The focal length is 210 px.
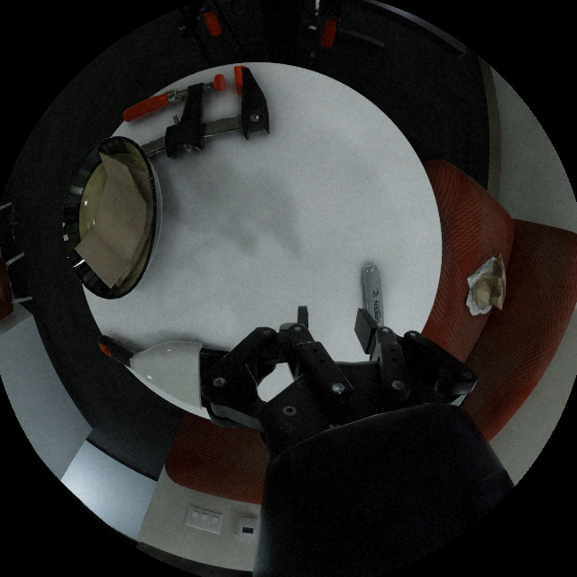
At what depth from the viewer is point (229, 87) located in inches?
6.46

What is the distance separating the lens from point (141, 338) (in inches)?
11.10

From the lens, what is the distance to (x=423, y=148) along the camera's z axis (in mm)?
744

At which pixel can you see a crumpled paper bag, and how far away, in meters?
(491, 281), 0.499 meters

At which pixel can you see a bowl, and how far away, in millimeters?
(74,225), 176 millimeters

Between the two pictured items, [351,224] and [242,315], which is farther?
[242,315]

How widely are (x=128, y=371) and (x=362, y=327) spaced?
197.9 cm

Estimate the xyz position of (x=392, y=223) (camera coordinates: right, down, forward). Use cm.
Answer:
(12.4, -7.8, 21.8)

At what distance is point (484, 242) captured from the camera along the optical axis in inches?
18.39

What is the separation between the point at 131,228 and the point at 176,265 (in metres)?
0.081

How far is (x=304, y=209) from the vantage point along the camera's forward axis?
21.7cm

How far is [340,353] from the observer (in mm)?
277

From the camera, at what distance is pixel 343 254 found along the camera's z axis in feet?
0.763

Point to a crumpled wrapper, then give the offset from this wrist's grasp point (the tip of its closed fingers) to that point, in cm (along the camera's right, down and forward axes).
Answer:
(474, 307), offset (64.4, 4.7, 36.9)

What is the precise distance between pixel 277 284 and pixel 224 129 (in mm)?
195

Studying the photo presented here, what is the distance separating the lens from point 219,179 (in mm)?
207

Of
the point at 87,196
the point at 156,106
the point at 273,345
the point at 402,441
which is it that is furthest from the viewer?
the point at 87,196

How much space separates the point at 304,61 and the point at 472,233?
1.115m

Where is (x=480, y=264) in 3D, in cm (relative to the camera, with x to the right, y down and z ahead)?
(65.8, -8.2, 49.4)
